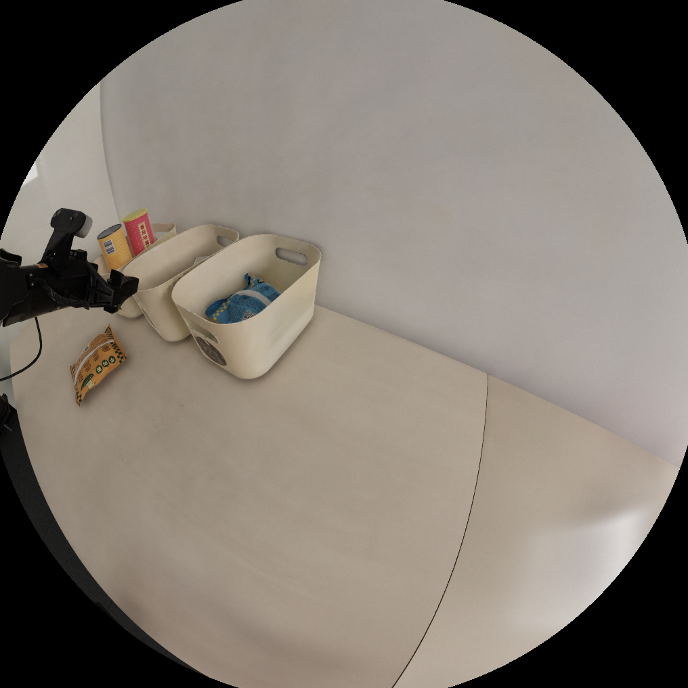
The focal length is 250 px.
How far away from the viewer does the orange snack bag at pixel x=94, y=370 sit? Report lengths in m. Approx. 0.302 m
How far apart are point x=135, y=470 and the orange snack bag at pixel x=94, y=370 in real space, point to point? Report lengths in m. Approx. 0.224 m
depth of point x=554, y=371
Report lengths in m. Approx. 0.371 m
Is the cream bin at pixel x=250, y=344 nearer to the point the photo was taken from than point x=235, y=199? Yep
